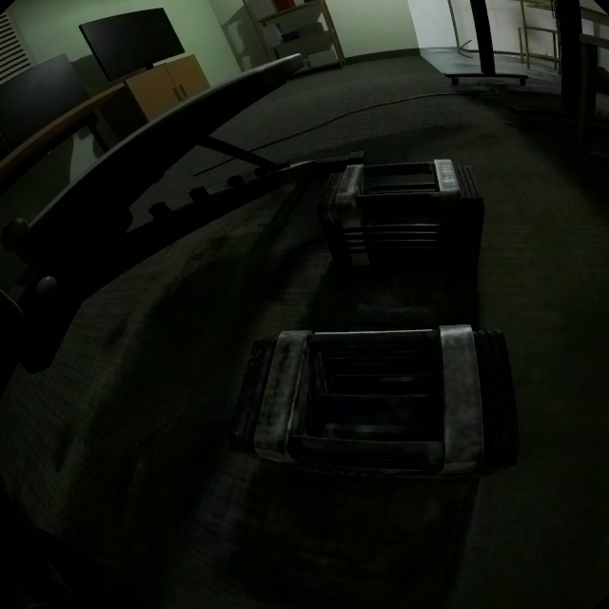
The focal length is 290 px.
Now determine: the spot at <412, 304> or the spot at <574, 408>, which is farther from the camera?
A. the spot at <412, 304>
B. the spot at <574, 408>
A.
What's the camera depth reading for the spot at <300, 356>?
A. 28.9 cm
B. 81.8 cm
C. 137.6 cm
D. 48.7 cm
A.
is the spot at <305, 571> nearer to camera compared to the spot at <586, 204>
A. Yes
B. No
A.
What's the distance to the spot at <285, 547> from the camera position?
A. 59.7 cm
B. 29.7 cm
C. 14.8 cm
B.
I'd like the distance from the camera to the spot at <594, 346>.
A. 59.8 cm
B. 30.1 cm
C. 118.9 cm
B.
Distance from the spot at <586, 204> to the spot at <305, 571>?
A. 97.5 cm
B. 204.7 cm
A.
